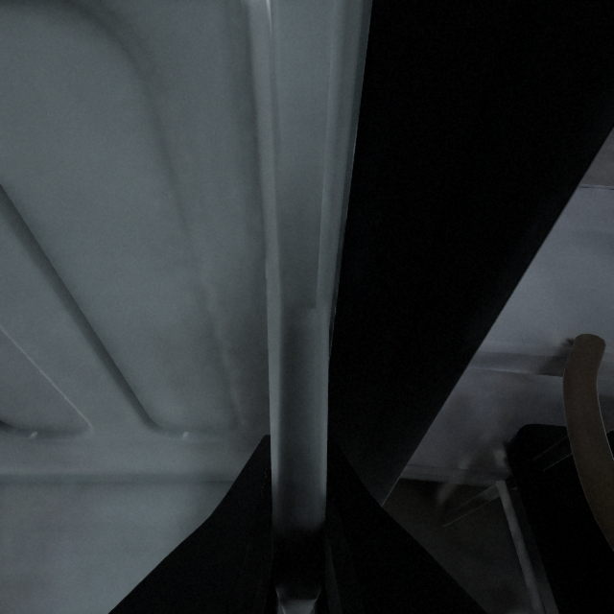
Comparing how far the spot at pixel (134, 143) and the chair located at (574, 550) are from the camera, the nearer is the spot at pixel (134, 143).
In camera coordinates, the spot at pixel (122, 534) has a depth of fifteen centimetres.
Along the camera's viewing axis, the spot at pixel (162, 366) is eleven centimetres out.
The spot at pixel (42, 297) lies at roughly eight centimetres from the camera.
